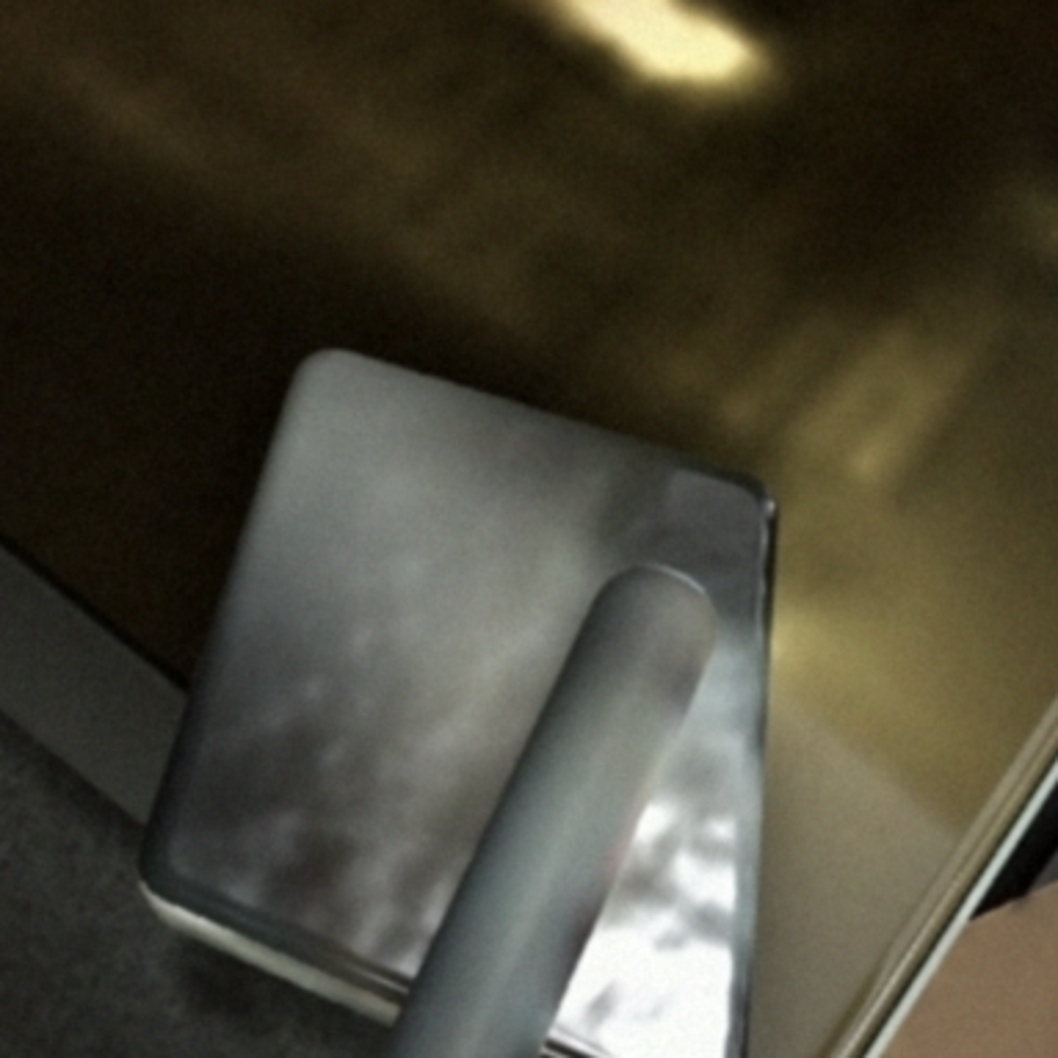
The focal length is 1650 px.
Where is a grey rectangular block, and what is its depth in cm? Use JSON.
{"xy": [498, 656], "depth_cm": 14.0}
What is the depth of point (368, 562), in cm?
14.1
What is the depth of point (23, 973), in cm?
41.4
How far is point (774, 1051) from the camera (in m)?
0.146
